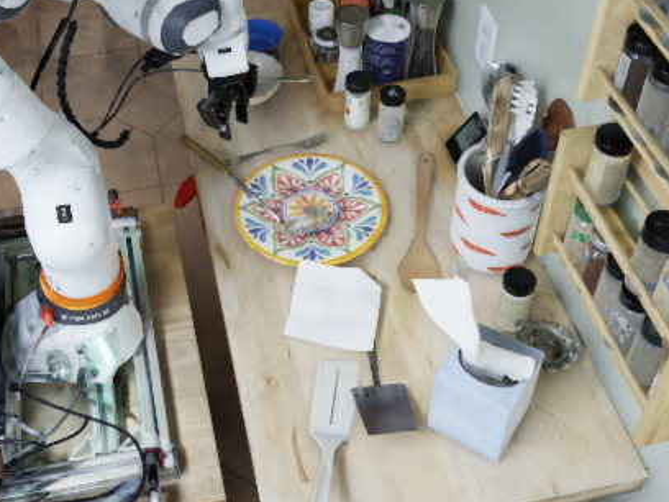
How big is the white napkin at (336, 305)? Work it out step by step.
Real size ~ 14.3 cm
Edges: (291, 299), (378, 312)
Apparent size = sqrt((378 - 291)**2 + (312 - 299)**2) = 88 px
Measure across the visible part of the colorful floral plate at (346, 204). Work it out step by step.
Real size ~ 26.7 cm
Edges: (234, 213), (386, 205)
Apparent size = sqrt((386 - 234)**2 + (213 - 205)**2) = 152 px
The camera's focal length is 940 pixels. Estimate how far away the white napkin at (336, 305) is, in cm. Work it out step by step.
Depth = focal length * real size / apparent size = 940 * 14.3 / 88 = 152.8 cm
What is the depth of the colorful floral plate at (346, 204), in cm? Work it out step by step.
Depth = focal length * real size / apparent size = 940 * 26.7 / 152 = 165.1 cm
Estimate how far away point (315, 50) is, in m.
1.878
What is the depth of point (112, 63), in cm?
343.4
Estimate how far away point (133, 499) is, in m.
1.317
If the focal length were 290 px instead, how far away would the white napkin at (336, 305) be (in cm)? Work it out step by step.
Depth = focal length * real size / apparent size = 290 * 14.3 / 88 = 47.1 cm
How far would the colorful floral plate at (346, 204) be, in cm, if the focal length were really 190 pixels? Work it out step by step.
Depth = focal length * real size / apparent size = 190 * 26.7 / 152 = 33.4 cm
